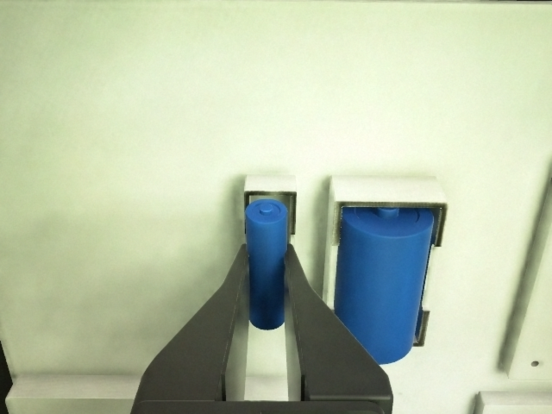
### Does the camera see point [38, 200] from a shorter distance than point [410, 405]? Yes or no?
yes

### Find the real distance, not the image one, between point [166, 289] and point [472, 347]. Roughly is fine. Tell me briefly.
Straight line: 14 cm.

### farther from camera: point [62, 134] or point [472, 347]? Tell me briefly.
Probably point [472, 347].

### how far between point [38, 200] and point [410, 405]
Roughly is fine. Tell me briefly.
They're about 19 cm apart.

